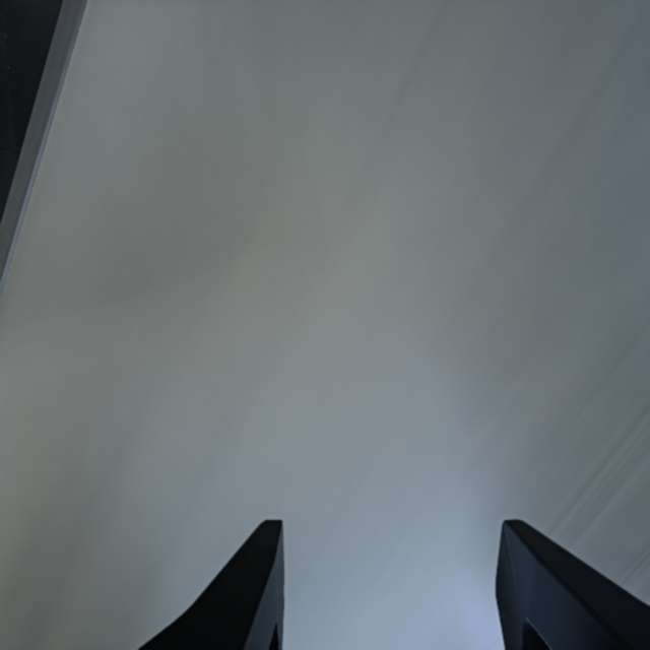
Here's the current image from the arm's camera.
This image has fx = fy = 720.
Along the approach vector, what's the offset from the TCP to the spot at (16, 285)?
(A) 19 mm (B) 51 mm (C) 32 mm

(B) 51 mm

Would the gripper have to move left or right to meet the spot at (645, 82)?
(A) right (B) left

(A) right

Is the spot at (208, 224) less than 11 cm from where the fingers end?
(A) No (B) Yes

(B) Yes

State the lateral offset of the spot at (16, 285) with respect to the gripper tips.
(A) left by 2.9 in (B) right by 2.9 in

(A) left by 2.9 in

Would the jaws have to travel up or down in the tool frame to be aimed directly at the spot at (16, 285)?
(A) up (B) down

(A) up

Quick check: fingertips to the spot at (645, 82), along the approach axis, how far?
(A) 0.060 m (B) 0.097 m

(B) 0.097 m

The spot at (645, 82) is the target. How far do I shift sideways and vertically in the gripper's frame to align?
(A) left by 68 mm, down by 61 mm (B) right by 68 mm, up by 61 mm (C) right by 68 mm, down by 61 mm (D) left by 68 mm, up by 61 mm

(B) right by 68 mm, up by 61 mm

